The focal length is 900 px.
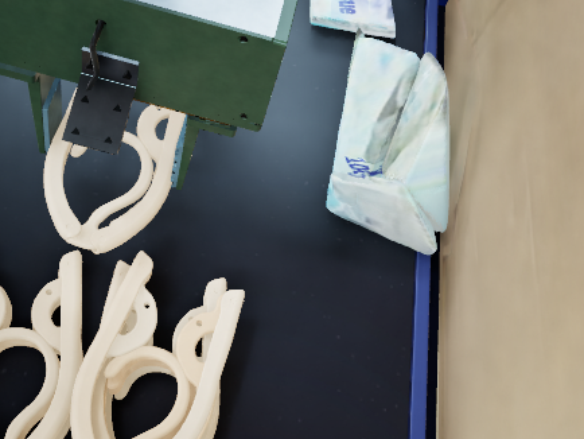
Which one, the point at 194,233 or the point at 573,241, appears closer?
the point at 573,241

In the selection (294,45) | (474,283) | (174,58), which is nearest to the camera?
(174,58)

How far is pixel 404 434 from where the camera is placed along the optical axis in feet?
1.803

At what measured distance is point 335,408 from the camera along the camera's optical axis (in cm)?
54.8

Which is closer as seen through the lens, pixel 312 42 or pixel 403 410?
pixel 403 410

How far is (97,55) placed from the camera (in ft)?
1.355

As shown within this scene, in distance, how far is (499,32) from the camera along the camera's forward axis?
1.915 feet

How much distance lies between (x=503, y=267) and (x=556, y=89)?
0.103 metres

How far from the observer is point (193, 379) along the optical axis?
500mm

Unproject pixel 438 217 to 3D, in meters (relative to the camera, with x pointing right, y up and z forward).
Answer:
(0.097, 0.002, 0.607)

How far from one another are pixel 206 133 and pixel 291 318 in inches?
5.66

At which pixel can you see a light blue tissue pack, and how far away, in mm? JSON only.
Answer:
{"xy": [394, 155], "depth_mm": 586}

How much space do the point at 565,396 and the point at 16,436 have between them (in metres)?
0.284

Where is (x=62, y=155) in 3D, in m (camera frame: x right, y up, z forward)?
(-0.131, 0.037, 0.511)

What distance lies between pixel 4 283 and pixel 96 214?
0.088 meters

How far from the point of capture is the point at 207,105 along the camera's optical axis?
434 mm

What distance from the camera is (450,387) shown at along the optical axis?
56.4 cm

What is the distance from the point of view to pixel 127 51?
1.344 ft
